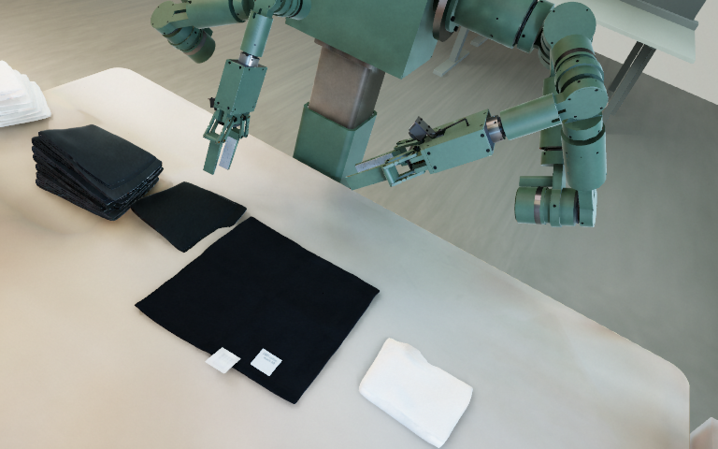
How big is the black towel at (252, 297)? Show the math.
True span: about 31.2 cm
Edge pixels: (197, 257), (332, 355)
Span in pixels = sqrt((332 - 197)^2 + (355 - 257)^2) = 167 px
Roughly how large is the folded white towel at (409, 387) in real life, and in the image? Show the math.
True span: about 16.5 cm
Edge pixels: (373, 362), (457, 420)
Span in pixels = sqrt((457 - 373)^2 + (420 - 362)^2) = 102 px
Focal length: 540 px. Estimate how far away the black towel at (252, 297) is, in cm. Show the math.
Depth = focal length * true span / span in pixels = 540 * 31.2 / 167 = 100.9 cm
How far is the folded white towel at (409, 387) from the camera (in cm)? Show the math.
Depth = focal length * true span / span in pixels = 540 * 16.5 / 102 = 87.4 cm
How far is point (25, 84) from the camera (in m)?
1.169
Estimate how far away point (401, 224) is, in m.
1.245
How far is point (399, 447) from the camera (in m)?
0.833
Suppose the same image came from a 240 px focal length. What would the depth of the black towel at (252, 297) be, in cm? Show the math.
Depth = focal length * true span / span in pixels = 240 * 31.2 / 167 = 44.8 cm
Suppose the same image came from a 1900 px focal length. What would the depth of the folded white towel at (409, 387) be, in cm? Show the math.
Depth = focal length * true span / span in pixels = 1900 * 16.5 / 102 = 307.4 cm
